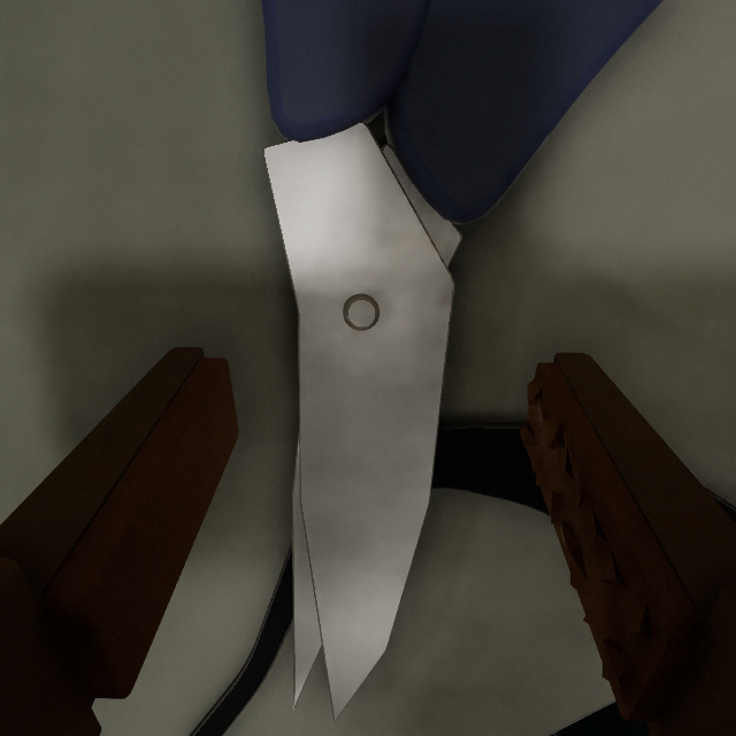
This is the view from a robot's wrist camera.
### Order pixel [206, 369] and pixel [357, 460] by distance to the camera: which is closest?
pixel [206, 369]

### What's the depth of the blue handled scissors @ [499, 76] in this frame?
roughly 7.1cm

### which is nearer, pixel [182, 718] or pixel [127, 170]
pixel [127, 170]

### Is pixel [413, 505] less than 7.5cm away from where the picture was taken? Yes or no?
no

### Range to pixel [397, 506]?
roughly 9.6cm

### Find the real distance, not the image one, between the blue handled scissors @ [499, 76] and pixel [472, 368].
roughly 4.7cm

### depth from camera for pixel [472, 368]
roughly 9.5cm

